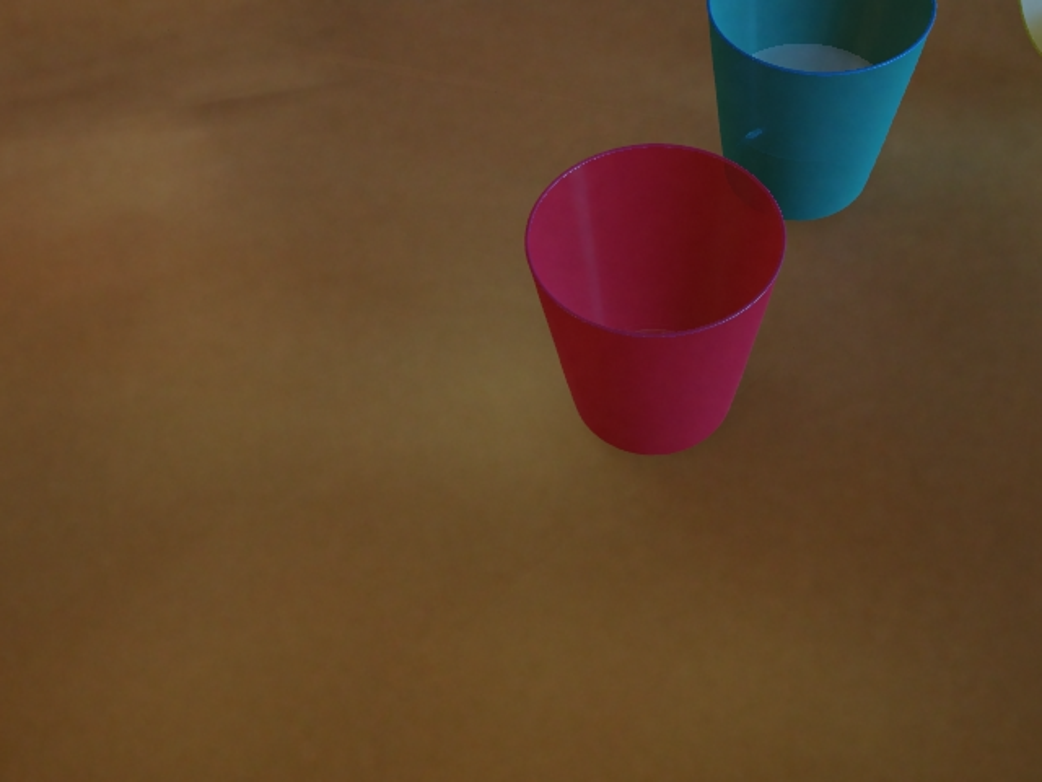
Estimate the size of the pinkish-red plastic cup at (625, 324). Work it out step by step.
Real size ≈ 9.8 cm
Edge pixels: (589, 429), (687, 146)
Size in the image = √((687 - 589)² + (429 - 146)²) = 299 px
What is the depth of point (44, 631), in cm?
38.6
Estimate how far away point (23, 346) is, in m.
0.46
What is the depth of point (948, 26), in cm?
51.9
